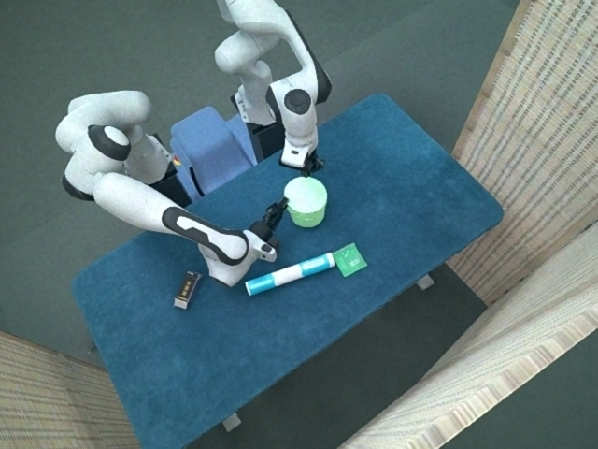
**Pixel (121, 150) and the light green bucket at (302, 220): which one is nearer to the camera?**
pixel (121, 150)

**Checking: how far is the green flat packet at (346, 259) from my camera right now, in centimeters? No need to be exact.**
around 150 cm

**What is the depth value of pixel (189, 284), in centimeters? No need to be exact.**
around 147 cm

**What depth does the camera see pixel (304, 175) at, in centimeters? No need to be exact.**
around 140 cm

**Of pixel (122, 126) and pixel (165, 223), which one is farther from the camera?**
pixel (122, 126)

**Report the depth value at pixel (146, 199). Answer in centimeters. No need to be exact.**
around 113 cm

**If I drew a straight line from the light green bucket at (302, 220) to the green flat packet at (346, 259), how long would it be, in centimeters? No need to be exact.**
around 20 cm

